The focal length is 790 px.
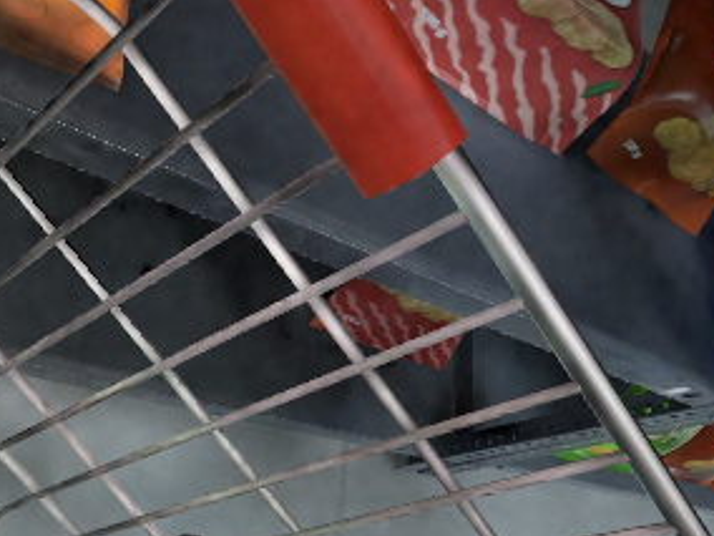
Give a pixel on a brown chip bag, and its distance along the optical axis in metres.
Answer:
[680,142], 0.641 metres

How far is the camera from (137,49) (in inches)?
7.11

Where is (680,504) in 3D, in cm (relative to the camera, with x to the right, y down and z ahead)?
(7.3, 5.3, 17.1)

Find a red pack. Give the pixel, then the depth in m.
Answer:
[526,41], 0.550 m

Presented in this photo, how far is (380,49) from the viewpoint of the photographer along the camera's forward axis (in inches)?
5.77

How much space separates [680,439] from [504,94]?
0.708 metres

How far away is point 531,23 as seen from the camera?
1.751 feet

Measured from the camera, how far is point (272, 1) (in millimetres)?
147

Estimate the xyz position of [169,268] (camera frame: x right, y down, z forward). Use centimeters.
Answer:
(-4.6, 0.0, 20.5)

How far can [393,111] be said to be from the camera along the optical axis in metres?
0.150

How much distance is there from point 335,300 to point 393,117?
0.786 m

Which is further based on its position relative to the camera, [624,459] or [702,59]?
[702,59]

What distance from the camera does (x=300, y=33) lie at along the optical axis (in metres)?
0.148

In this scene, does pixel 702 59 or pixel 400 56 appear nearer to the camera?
pixel 400 56

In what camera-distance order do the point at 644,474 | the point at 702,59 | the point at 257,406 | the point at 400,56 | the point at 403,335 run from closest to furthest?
the point at 400,56 → the point at 644,474 → the point at 257,406 → the point at 702,59 → the point at 403,335

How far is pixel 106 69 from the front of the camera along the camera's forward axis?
1.284 feet

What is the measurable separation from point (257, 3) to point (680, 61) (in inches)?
21.95

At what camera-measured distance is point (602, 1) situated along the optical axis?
22.36 inches

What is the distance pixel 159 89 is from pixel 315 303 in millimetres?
60
